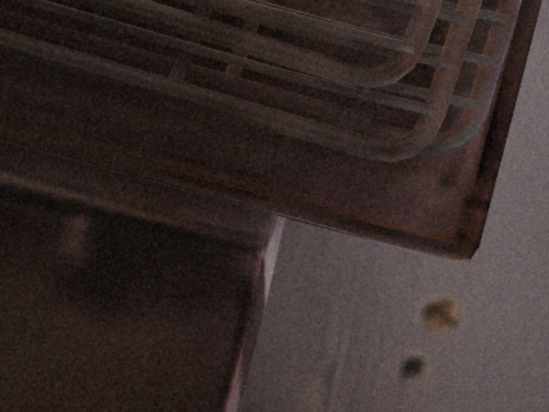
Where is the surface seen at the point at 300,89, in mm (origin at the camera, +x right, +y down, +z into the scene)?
(8, -35, 426)

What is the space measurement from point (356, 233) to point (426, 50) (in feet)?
0.183

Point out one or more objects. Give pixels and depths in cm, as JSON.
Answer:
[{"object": "wire tray", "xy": [424, 10], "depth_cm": 36.0}]

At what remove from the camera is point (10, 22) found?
0.410m

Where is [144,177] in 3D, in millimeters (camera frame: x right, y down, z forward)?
(-38, -8, 413)

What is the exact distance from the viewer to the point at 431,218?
16.15 inches

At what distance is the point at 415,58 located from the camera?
35.7 cm

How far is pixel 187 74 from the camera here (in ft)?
1.318

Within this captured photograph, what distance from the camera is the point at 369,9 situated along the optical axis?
43.3 cm

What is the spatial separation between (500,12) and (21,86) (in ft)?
0.478

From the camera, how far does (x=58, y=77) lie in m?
0.431

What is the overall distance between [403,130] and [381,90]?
0.035m

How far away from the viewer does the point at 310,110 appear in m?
0.396

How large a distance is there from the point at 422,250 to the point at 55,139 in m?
0.113

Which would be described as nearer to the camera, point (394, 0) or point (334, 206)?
point (394, 0)

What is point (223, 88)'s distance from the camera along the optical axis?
0.400m

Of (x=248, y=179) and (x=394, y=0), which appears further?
(x=248, y=179)

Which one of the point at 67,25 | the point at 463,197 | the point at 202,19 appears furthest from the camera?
the point at 67,25
